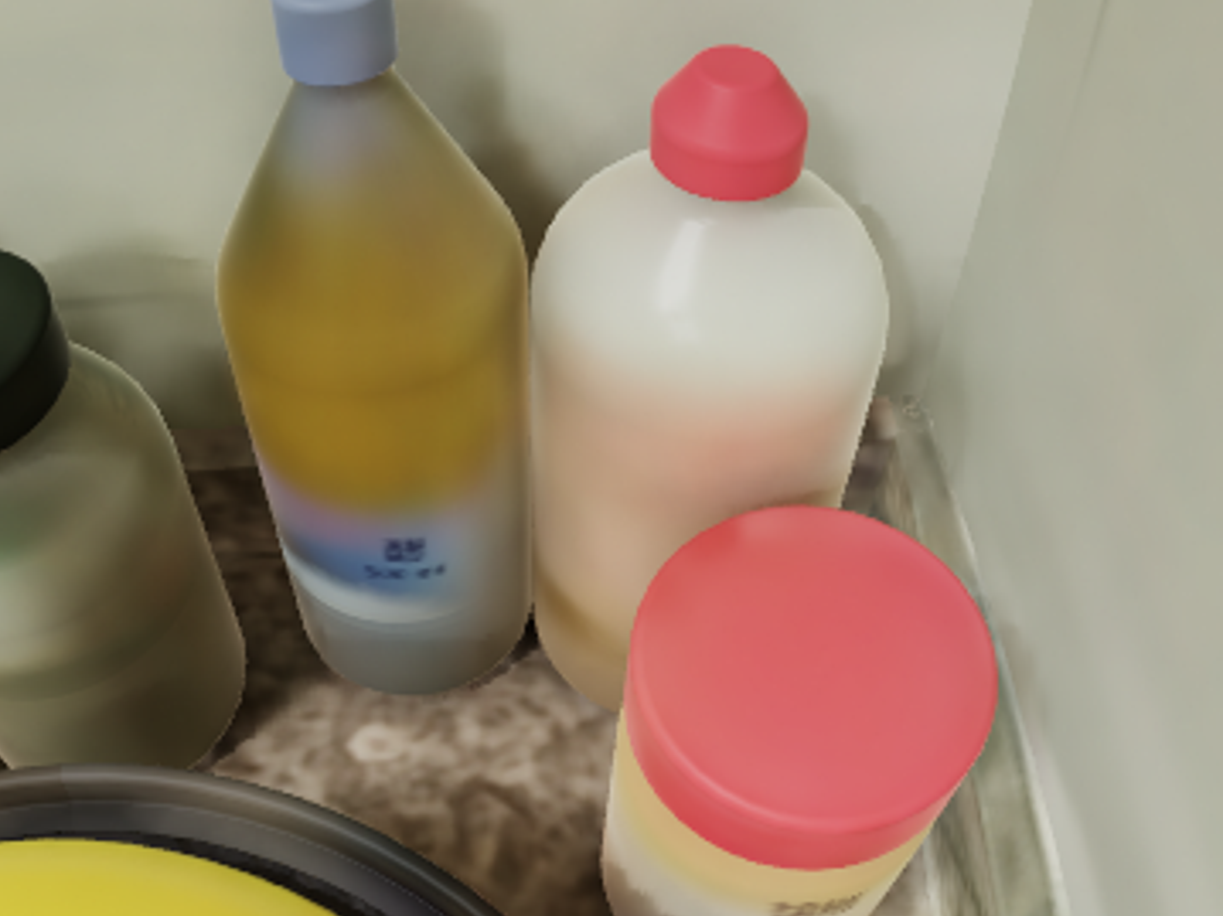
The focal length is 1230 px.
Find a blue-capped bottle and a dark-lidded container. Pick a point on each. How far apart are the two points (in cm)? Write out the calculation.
Blue-capped bottle: pixel (383, 406), depth ~ 25.2 cm
Dark-lidded container: pixel (69, 478), depth ~ 25.7 cm
Difference across the image ~ 6.9 cm
Depth difference = 25.7 - 25.2 = 0.5 cm
Total distance = sqrt(difference across the image**2 + depth difference**2) = sqrt(6.9**2 + 0.5**2) = 6.9 cm
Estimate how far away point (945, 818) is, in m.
0.292
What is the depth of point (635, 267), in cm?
23.7
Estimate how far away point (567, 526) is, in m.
0.291
